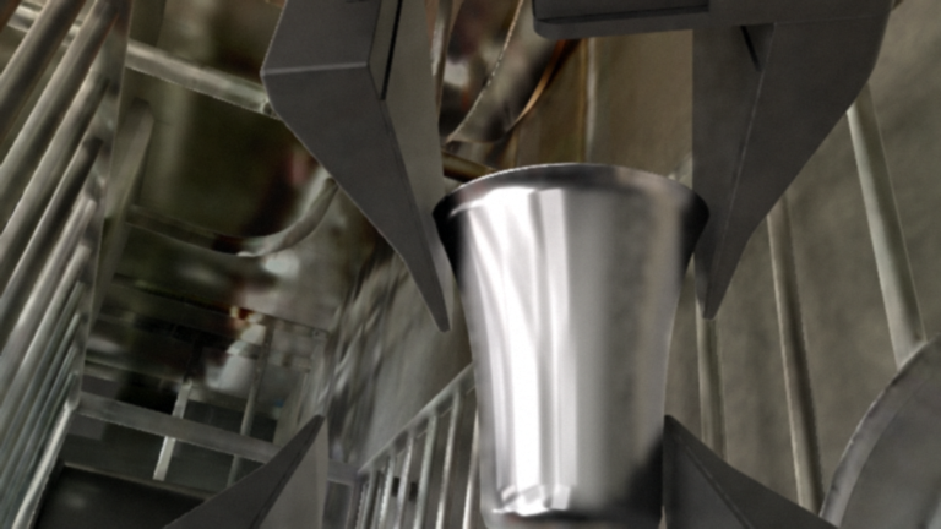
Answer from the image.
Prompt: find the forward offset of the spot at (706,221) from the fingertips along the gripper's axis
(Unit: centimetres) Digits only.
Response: 1.1

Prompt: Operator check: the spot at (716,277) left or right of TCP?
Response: right

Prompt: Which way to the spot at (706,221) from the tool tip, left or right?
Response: right

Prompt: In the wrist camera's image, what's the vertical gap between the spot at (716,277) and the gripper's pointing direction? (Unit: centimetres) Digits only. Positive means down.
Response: -3.6

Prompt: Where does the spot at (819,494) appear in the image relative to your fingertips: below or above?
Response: below

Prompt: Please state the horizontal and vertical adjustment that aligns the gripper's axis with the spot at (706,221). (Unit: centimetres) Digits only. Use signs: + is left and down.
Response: -4.8, -4.8

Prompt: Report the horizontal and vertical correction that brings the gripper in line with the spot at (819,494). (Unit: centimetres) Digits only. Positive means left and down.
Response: -17.8, +12.5

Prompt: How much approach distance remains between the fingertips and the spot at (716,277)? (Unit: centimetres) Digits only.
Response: 0.7

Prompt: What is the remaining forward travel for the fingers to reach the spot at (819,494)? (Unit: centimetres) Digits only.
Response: 23.4

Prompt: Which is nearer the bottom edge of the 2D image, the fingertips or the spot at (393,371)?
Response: the fingertips

